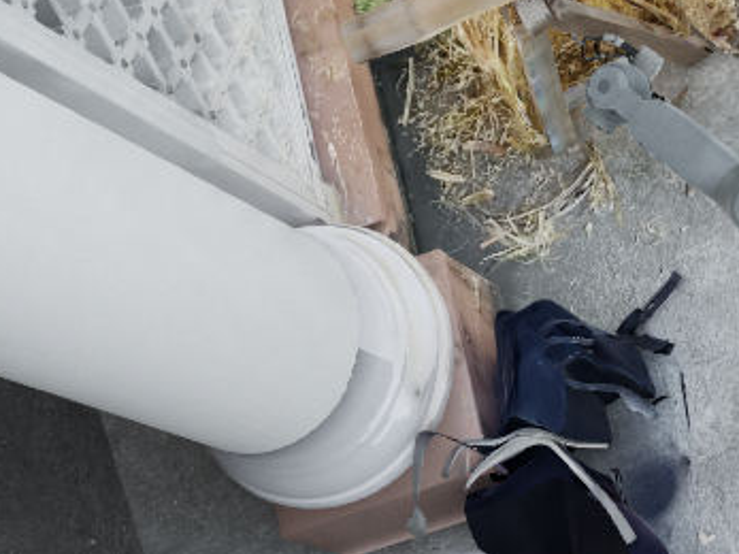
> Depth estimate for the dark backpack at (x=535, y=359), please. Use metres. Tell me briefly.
It's about 3.88 m away.
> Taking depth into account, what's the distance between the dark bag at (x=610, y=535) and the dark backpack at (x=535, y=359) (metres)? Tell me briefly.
It comes to 0.33 m.
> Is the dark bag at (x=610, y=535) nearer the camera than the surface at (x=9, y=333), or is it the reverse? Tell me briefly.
Pretty sure it's the surface at (x=9, y=333).
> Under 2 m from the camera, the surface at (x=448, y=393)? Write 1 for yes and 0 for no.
0
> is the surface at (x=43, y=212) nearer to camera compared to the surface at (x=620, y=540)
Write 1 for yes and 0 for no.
1
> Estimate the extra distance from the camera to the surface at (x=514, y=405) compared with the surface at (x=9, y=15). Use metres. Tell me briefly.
Estimated 0.66 m.
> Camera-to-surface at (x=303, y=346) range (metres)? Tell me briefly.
Estimated at 3.53 m.
